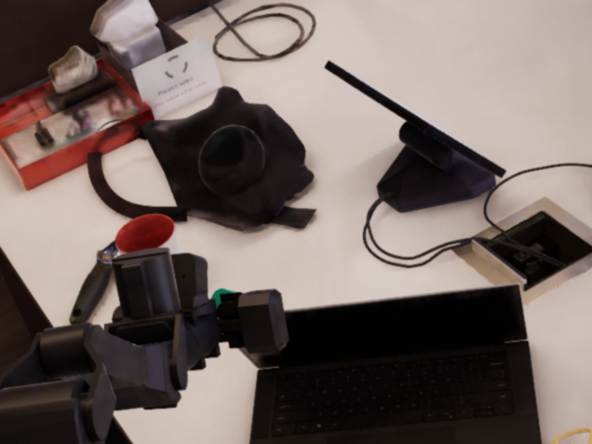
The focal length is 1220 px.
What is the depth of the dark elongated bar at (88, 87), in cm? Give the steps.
Physical size ~ 12.9 cm
Edge pixels: (46, 106), (111, 77)
Size in the image = sqrt((111 - 46)**2 + (106 - 77)**2) = 71 px
Depth = focal length * physical size / size in the image = 1220 * 12.9 / 71 = 221.7 cm
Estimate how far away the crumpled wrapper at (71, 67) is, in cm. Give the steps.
Physical size ~ 8.6 cm
Edge pixels: (50, 77), (93, 57)
Size in the image = sqrt((93 - 50)**2 + (77 - 57)**2) = 47 px
Depth = focal length * physical size / size in the image = 1220 * 8.6 / 47 = 223.2 cm
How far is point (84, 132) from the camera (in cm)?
212.7
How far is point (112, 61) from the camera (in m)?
2.260
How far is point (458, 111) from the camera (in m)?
1.943
